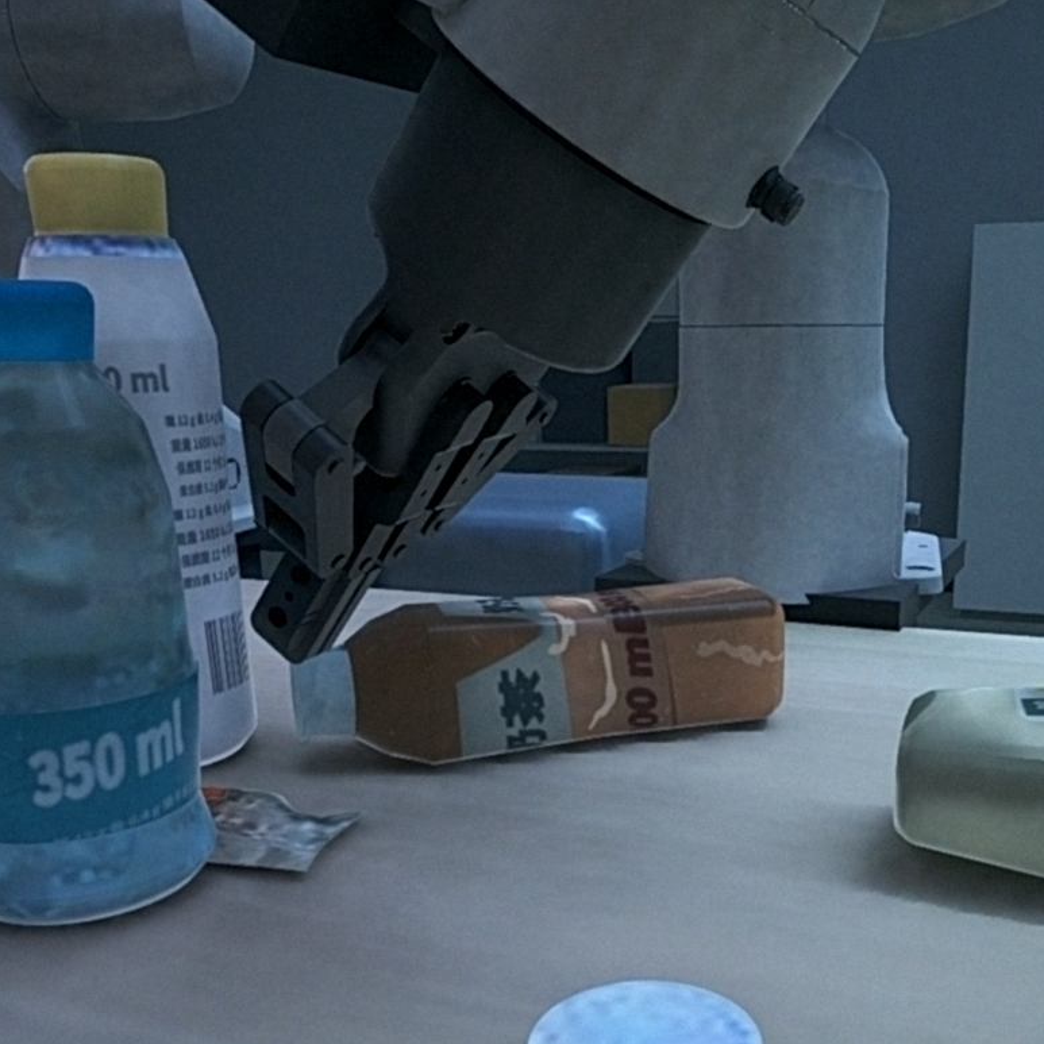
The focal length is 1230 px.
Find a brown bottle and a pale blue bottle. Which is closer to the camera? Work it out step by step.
Brown bottle: pixel (666, 642), depth ≈ 44.6 cm
Pale blue bottle: pixel (3, 527), depth ≈ 28.9 cm
Depths: 28.9 < 44.6
Closer to the camera: pale blue bottle
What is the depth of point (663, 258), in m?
0.289
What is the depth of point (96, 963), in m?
0.298
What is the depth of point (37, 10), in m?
0.757
